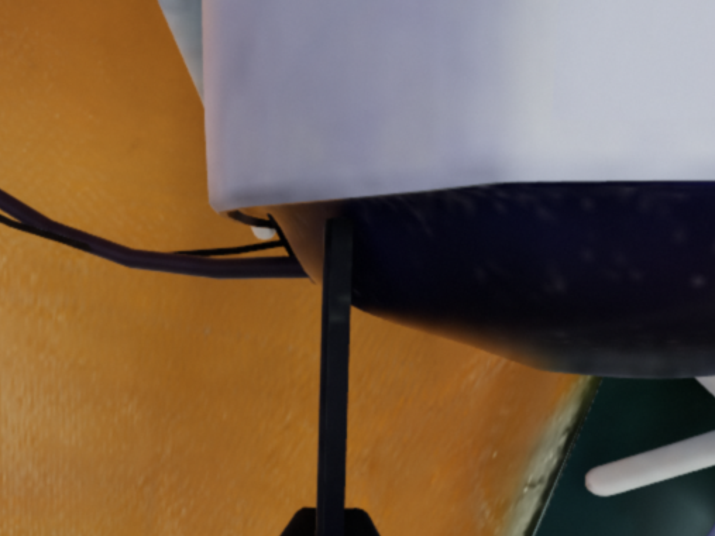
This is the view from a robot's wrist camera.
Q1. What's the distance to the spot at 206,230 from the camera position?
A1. It's roughly 0.291 meters from the lens.

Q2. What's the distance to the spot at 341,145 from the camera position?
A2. It's roughly 0.074 meters from the lens.

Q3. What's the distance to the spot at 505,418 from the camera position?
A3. It's roughly 0.352 meters from the lens.

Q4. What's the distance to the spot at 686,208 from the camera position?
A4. It's roughly 0.069 meters from the lens.

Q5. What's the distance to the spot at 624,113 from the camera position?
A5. It's roughly 0.061 meters from the lens.

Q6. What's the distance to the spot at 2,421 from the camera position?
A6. It's roughly 0.310 meters from the lens.

